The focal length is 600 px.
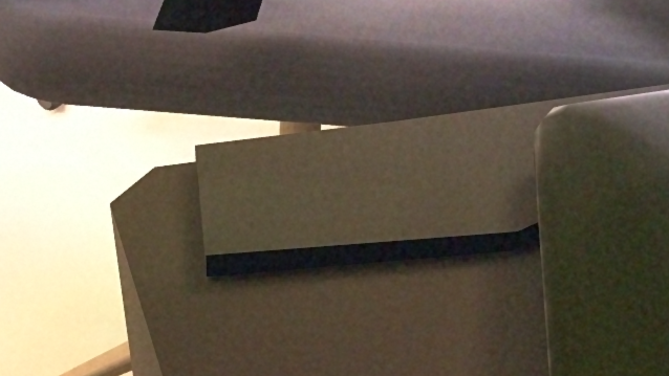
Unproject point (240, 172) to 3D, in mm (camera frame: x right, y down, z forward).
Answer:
(-21, -3, 134)

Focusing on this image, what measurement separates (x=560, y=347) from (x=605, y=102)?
0.077 metres

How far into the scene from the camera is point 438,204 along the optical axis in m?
0.128

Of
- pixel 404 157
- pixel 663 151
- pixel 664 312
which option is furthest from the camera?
pixel 404 157

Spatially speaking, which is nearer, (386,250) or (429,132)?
(386,250)

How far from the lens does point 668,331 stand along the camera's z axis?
2.46 inches

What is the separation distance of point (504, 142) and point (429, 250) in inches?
2.17

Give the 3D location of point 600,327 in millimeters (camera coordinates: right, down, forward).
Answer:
(31, 16, 68)

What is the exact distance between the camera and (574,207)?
0.305ft

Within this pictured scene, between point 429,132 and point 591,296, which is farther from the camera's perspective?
point 429,132

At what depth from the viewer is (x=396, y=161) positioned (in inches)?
5.69

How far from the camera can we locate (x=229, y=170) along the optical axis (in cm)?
13.4

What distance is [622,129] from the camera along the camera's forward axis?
10.8cm

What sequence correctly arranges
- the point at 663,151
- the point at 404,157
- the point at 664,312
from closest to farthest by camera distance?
the point at 664,312, the point at 663,151, the point at 404,157

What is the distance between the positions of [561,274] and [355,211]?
0.050 m

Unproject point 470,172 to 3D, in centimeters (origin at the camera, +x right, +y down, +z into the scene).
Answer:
(3.2, -0.4, 14.3)

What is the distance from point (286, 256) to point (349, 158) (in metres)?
0.041

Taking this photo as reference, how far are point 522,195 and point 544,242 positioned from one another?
4.0 centimetres

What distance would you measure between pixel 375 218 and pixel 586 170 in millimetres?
41

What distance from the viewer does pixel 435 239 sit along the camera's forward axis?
117mm

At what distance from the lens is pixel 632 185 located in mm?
90

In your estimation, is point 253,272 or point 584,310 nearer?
point 584,310

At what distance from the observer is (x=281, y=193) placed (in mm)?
127
